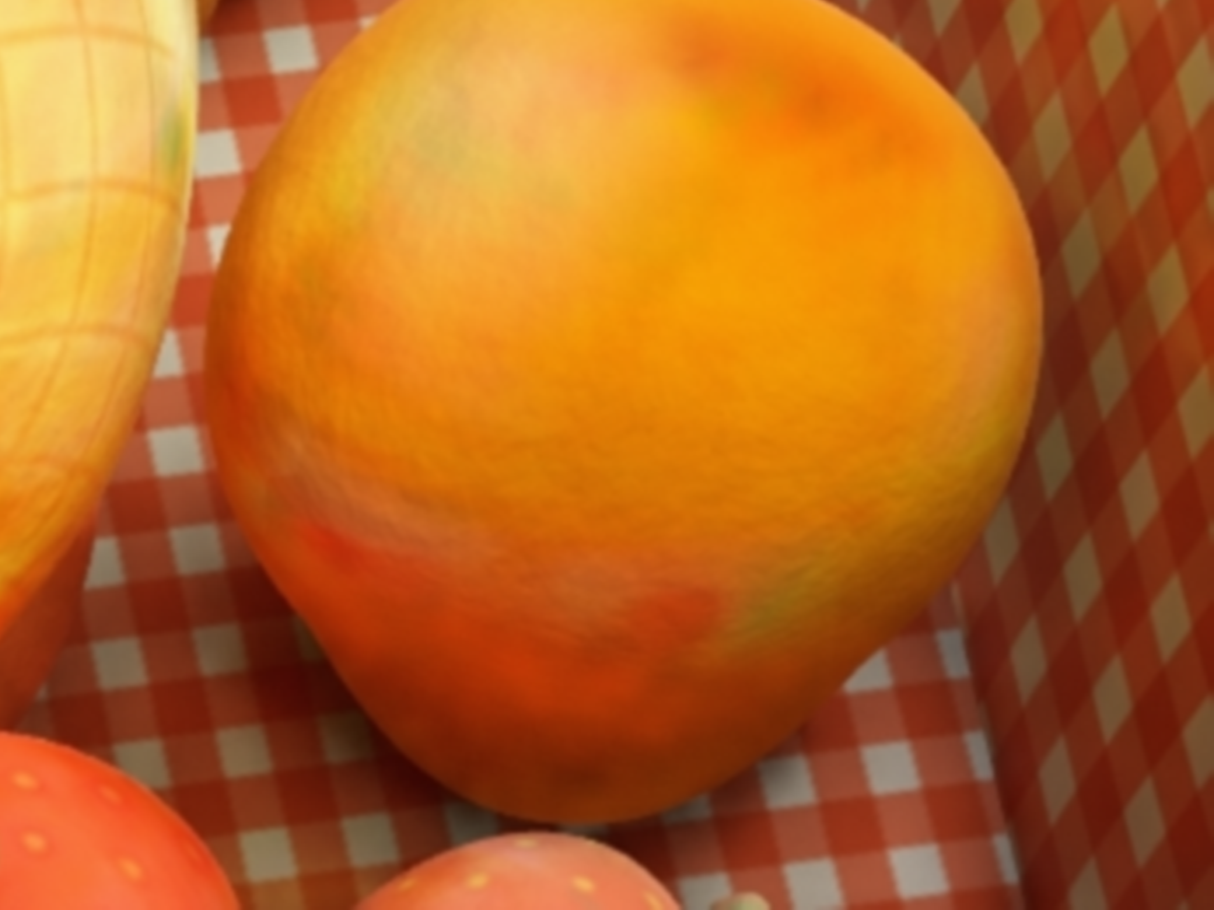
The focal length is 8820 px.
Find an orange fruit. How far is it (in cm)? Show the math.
Position in the image: (596, 481)
Opposite edges: (320, 643), (907, 56)
Size in pixels = sqrt((907 - 320)^2 + (643 - 56)^2) = 830 px
Physical size: about 5.8 cm
Distance = focal length * physical size / size in pixels = 8820 * 5.8 / 830 = 61.6 cm
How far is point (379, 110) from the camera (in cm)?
60.9
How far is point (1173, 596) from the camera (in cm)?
62.7
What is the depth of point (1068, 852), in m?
0.643
